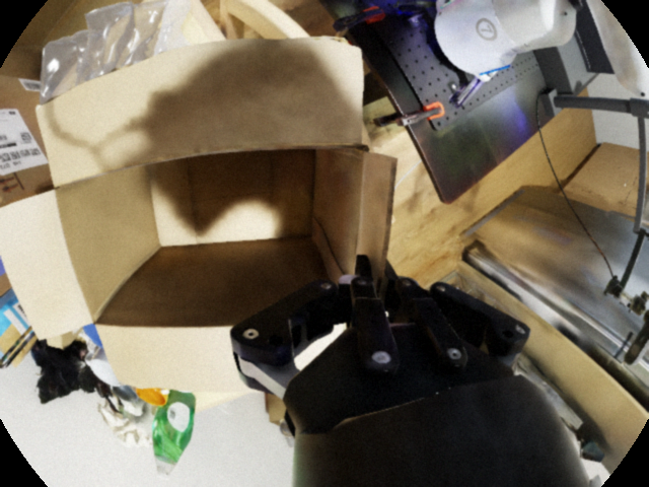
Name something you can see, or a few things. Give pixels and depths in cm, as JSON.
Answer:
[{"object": "green dish soap bottle", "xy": [164, 429], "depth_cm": 40.3}]

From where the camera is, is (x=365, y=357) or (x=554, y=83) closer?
(x=365, y=357)

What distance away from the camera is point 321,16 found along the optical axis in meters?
0.898

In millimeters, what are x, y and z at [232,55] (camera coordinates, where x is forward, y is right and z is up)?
(140, -66, 136)

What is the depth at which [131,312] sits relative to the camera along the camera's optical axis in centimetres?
23.4

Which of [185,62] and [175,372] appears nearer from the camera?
[185,62]

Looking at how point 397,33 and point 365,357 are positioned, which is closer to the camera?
point 365,357

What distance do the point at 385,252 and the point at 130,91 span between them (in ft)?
0.729

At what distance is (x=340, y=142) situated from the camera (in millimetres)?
189

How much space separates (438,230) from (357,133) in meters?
1.419

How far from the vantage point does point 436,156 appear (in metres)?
0.452

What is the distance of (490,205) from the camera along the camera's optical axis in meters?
1.456

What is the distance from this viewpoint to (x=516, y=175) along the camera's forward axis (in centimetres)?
141.8

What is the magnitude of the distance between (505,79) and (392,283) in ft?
2.019

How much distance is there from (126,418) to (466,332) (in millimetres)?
856

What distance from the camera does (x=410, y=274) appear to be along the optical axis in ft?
4.954

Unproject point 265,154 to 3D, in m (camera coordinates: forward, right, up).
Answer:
(0.399, -0.099, 0.148)

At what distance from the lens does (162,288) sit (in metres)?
0.287
